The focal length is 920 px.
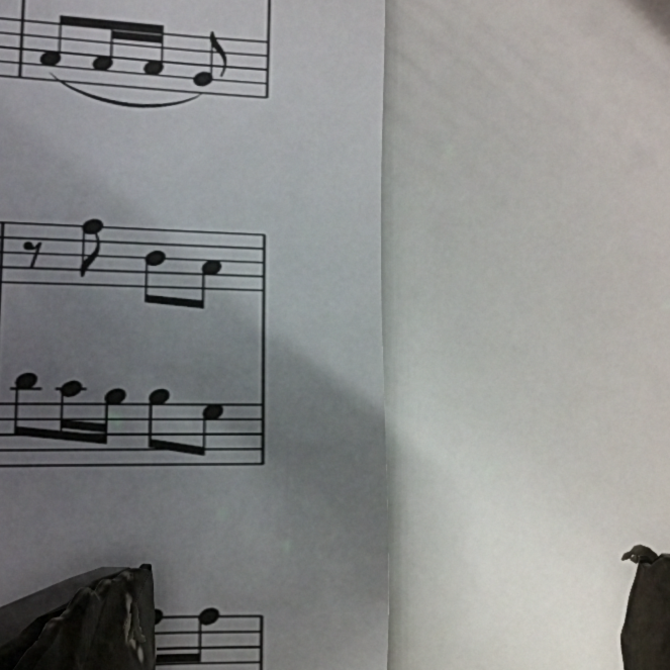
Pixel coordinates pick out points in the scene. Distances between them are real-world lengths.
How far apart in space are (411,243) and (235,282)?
24 mm

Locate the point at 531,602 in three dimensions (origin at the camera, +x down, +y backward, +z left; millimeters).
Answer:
(34, -117, -25)

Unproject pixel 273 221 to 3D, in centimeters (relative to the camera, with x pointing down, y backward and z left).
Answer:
(-1.4, -11.1, 0.7)

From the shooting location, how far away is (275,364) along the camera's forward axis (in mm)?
108

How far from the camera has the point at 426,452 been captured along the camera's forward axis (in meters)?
0.12

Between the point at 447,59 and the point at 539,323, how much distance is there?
0.120ft

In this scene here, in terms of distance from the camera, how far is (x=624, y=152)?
122 millimetres

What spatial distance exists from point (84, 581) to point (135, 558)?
0.110 ft

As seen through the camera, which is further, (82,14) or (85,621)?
(82,14)

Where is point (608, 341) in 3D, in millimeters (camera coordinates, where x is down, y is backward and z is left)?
(1, -120, -36)

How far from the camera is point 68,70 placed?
0.350 feet

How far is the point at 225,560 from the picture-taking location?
10.4cm

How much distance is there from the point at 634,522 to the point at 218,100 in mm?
75

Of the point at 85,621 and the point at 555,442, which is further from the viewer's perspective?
the point at 555,442

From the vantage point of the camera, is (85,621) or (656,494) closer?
(85,621)

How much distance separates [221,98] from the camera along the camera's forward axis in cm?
11.0

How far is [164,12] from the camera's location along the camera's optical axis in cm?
11.0

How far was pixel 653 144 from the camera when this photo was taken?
0.12 m

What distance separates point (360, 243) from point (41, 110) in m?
0.04

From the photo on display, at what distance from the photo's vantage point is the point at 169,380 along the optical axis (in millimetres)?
106
